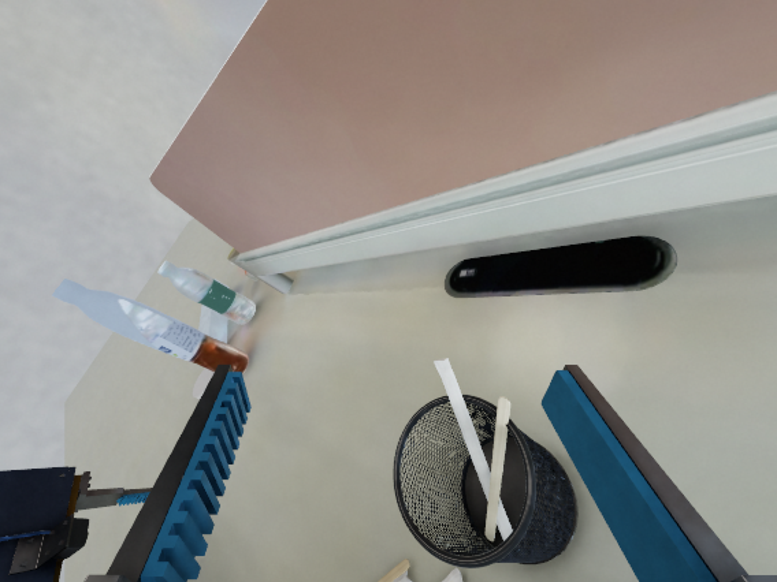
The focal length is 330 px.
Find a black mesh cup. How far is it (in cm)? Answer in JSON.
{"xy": [530, 517], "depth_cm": 16.5}
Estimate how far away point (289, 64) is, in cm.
24.1
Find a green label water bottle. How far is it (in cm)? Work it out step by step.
Location: (208, 286)
Edge pixels: (172, 273), (253, 315)
Size in pixels = √((253 − 172)² + (315 − 273)²) = 91 px
Physical size ≈ 18.9 cm
Depth = focal length × physical size ÷ size in pixels = 330 × 18.9 ÷ 91 = 68.5 cm
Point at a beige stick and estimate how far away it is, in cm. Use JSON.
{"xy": [501, 416], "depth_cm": 19.4}
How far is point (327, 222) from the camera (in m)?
0.42
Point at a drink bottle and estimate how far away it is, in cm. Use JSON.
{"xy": [153, 335], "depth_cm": 55.1}
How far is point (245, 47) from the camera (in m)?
0.24
